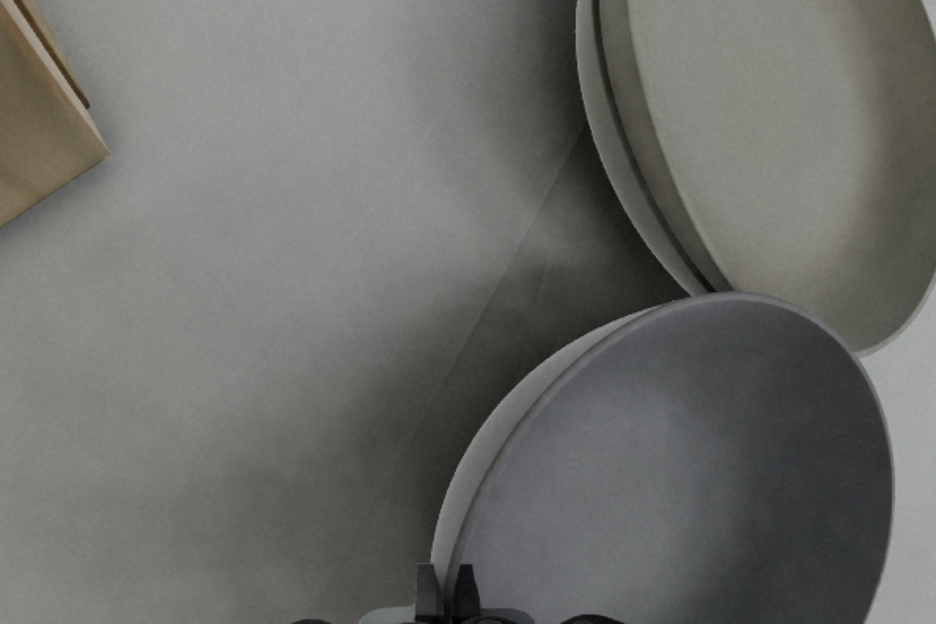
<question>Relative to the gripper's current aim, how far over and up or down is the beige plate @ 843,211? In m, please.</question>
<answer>0.190 right, 0.125 up</answer>
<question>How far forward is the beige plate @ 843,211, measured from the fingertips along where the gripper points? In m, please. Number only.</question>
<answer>0.090</answer>
